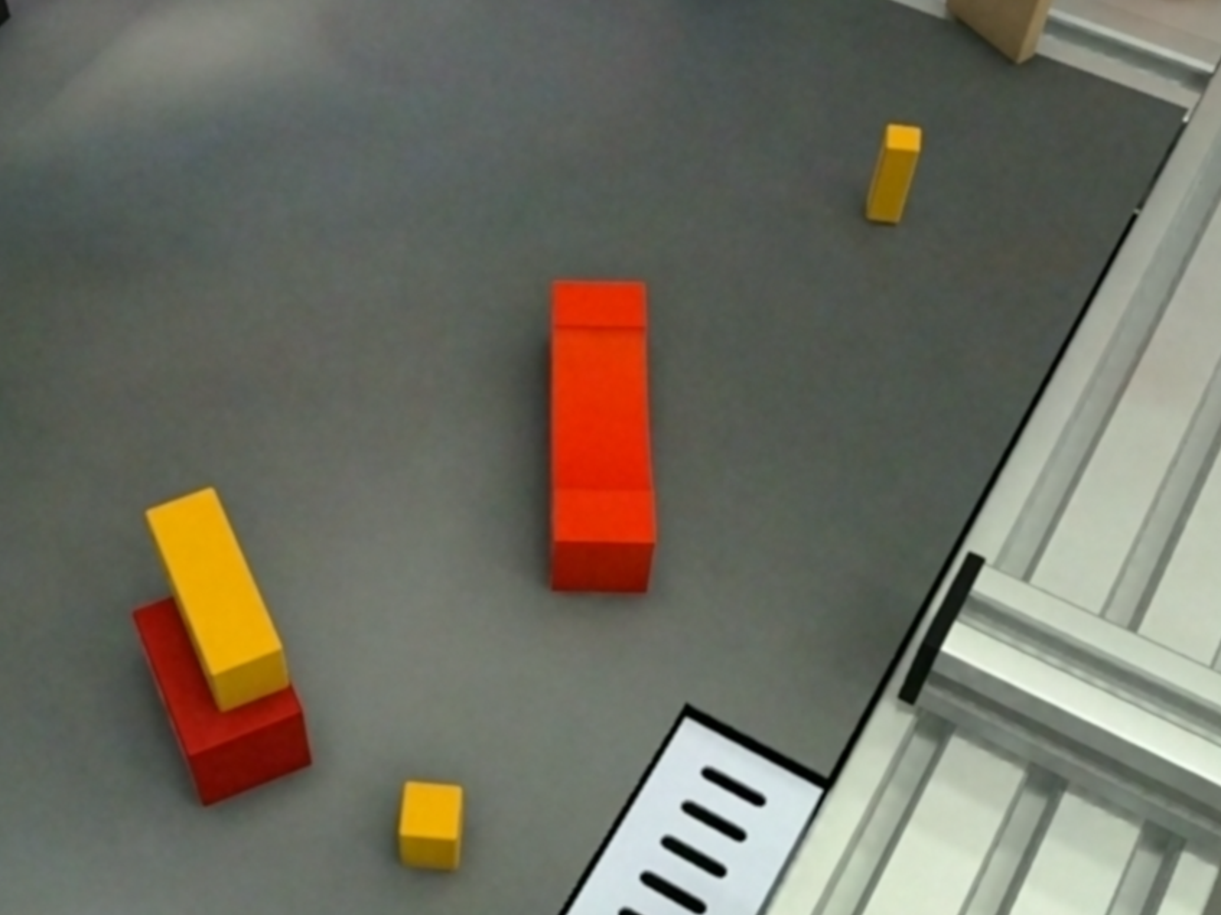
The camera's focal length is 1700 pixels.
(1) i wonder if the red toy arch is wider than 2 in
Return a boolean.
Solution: false
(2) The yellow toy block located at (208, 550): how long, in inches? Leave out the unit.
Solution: 2.1
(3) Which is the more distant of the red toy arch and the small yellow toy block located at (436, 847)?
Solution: red toy arch
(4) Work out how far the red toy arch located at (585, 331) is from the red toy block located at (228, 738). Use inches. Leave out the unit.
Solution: 6.2
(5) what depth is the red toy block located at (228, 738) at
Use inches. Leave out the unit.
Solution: 16.0
